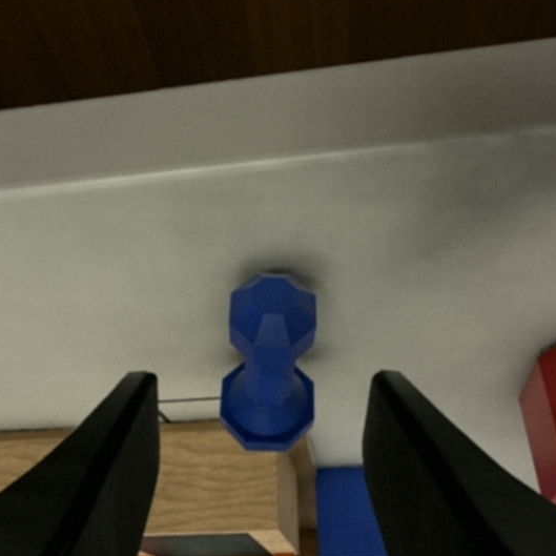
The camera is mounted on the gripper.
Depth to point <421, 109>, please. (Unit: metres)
Approximately 0.111 metres.
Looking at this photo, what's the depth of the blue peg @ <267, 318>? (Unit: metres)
Roughly 0.129 metres.
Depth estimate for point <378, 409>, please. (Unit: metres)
About 0.114 metres from the camera.
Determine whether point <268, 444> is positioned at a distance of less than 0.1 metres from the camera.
No.
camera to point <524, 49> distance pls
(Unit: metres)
Roughly 0.116 metres.
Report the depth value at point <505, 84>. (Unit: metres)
0.112 metres.
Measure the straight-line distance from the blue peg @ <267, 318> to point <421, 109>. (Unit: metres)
Around 0.053 metres.
